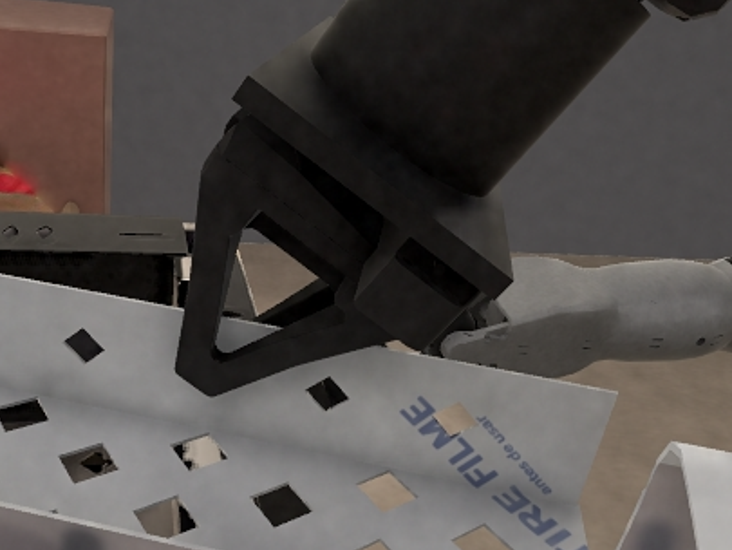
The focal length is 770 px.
Does pixel column 51, row 418 lie farther from the camera than pixel column 20, row 245? Yes or no?
no
Does pixel column 391, row 17 fall at a range of less than 30 centimetres from the camera? Yes or no?
yes
what is distance of pixel column 514, row 400 to the camera
I need it in cm.
approximately 22.2 centimetres
